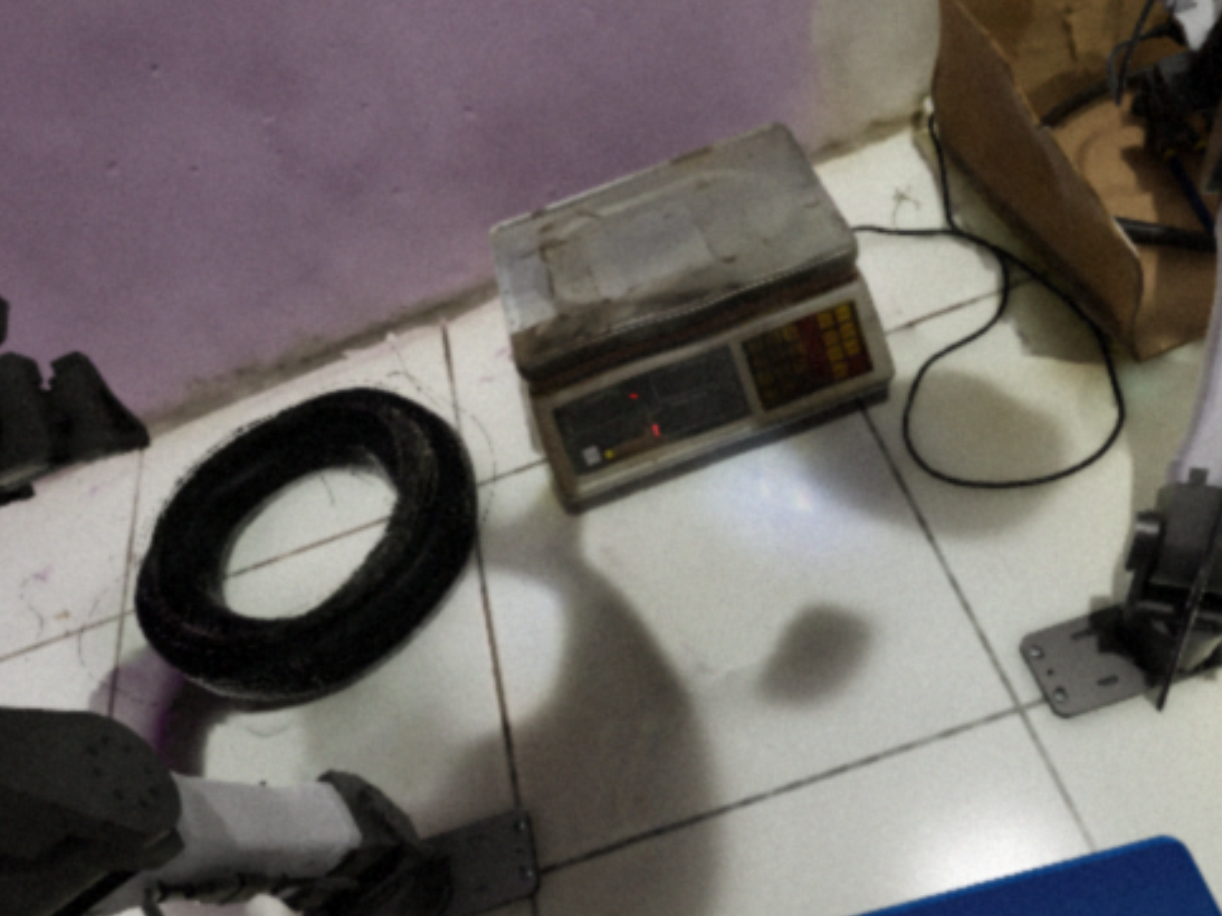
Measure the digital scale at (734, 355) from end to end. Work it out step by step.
Real size ≈ 33.9 cm
Opposite edges: (541, 445), (879, 320)
Size in pixels = sqrt((879 - 541)^2 + (445 - 320)^2) = 360 px
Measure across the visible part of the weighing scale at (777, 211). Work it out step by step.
Real size ≈ 33.1 cm
Opposite edges: (503, 309), (824, 188)
Size in pixels = sqrt((824 - 503)^2 + (309 - 188)^2) = 343 px
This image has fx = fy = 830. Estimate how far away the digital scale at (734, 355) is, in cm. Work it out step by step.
Depth = focal length * real size / size in pixels = 830 * 33.9 / 360 = 78.2 cm
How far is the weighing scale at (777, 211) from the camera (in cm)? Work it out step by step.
Depth = focal length * real size / size in pixels = 830 * 33.1 / 343 = 80.1 cm
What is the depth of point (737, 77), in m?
0.89
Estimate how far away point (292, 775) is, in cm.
75.6
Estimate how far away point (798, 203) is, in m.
0.79
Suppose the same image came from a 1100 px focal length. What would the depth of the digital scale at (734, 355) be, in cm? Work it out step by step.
Depth = focal length * real size / size in pixels = 1100 * 33.9 / 360 = 103.6 cm
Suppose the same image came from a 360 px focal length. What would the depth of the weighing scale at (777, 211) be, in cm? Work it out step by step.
Depth = focal length * real size / size in pixels = 360 * 33.1 / 343 = 34.7 cm
